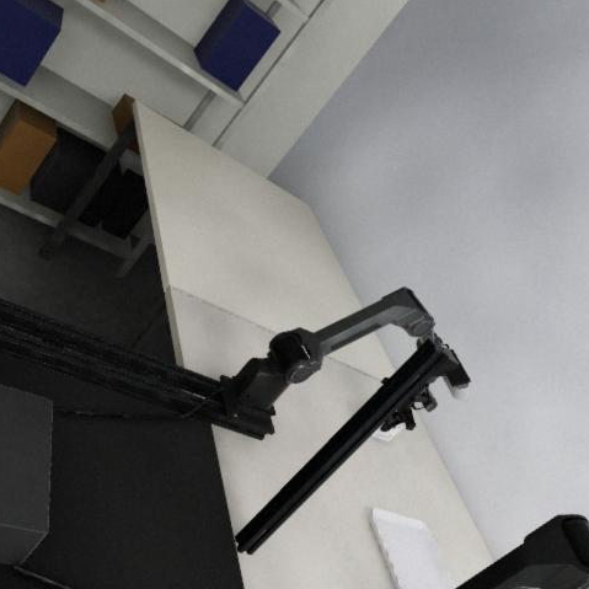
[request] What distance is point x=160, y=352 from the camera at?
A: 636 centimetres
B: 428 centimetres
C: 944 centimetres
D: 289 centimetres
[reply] D
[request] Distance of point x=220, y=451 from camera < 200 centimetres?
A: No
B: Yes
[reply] B
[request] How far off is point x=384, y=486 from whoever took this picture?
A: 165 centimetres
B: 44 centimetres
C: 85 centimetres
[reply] A
